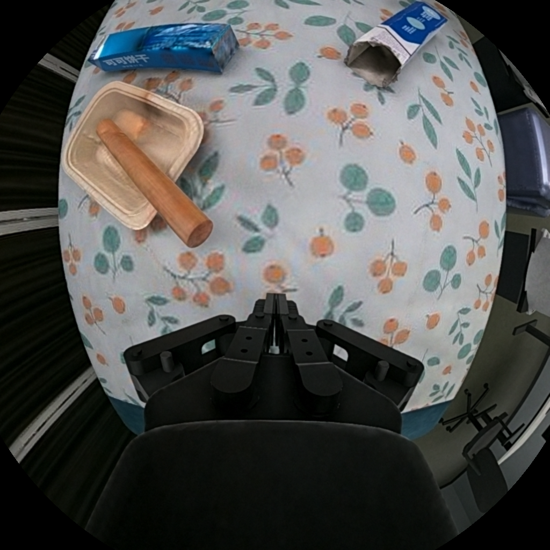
> Work out which of point [237, 361] and the blue toothpaste box at [382, 60] is closer to the camera.
Point [237, 361]
> What's the range from the camera to point [209, 42]?
120 mm
> what is distance of the brown wooden rolling pin at [131, 157] to the camera
146 mm
